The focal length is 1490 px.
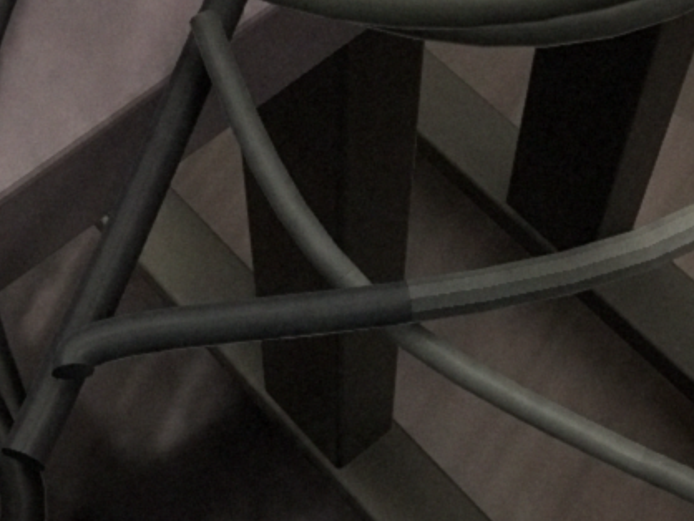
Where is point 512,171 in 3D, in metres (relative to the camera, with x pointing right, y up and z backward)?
(0.116, 0.063, -1.077)

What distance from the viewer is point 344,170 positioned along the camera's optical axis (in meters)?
0.680

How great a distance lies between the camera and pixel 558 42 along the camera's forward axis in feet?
0.498

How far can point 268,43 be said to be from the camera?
0.193 meters

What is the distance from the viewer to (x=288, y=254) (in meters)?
0.813

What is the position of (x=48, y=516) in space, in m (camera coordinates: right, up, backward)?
(-0.219, -0.189, -1.086)

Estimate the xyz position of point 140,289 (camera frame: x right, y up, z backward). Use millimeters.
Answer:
(-164, -23, -1177)

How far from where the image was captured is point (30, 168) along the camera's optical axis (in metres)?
0.176

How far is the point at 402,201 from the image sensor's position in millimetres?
754

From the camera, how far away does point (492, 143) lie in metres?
1.140

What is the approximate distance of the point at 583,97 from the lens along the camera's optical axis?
0.941 meters

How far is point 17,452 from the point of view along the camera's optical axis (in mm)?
151
